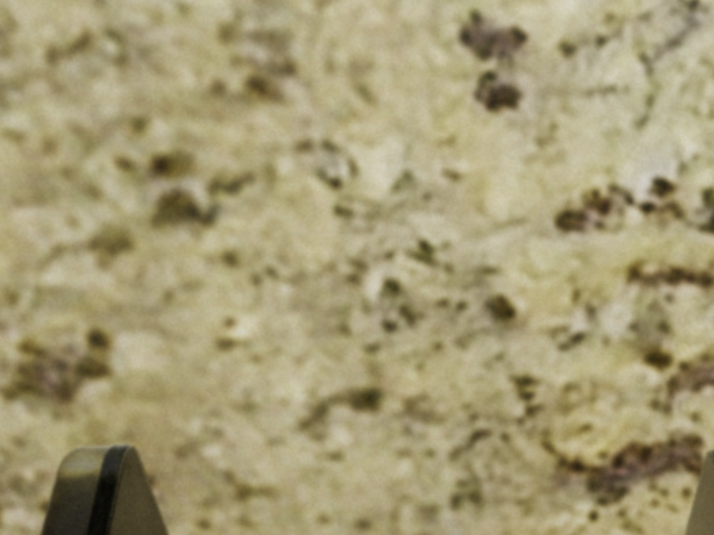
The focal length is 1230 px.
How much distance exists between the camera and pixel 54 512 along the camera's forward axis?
112 millimetres

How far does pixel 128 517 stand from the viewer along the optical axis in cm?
11.7

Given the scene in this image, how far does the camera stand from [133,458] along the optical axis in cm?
11.9

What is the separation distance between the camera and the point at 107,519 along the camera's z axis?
0.365 feet

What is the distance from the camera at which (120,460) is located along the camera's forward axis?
116 millimetres

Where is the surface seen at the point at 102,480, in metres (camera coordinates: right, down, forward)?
(-0.023, 0.019, 0.114)

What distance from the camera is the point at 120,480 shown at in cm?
11.4

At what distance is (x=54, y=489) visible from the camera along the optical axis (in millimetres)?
114

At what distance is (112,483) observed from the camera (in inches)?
4.48

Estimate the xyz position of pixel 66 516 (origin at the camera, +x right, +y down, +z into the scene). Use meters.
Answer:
(-0.026, 0.022, 0.112)

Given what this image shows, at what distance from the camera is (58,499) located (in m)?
0.113
